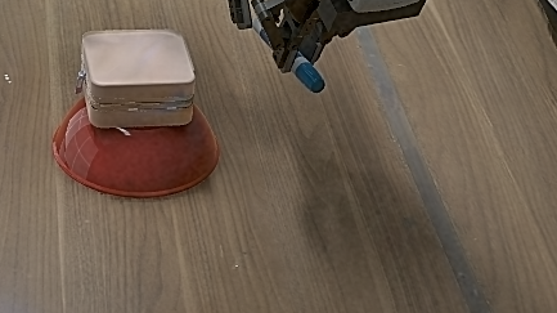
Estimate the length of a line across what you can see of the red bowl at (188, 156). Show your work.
Real span: about 16.3 cm
Edge pixels: (52, 143), (219, 153)
Apparent span = sqrt((219 - 52)^2 + (153 - 143)^2) = 167 px
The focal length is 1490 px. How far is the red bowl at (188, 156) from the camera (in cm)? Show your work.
Depth = focal length * real span / apparent span = 1490 * 16.3 / 167 = 145.4 cm
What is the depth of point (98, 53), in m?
1.413
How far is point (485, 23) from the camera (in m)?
1.742
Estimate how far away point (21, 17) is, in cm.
165.4
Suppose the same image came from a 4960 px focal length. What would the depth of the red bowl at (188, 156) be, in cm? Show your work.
Depth = focal length * real span / apparent span = 4960 * 16.3 / 167 = 484.1 cm
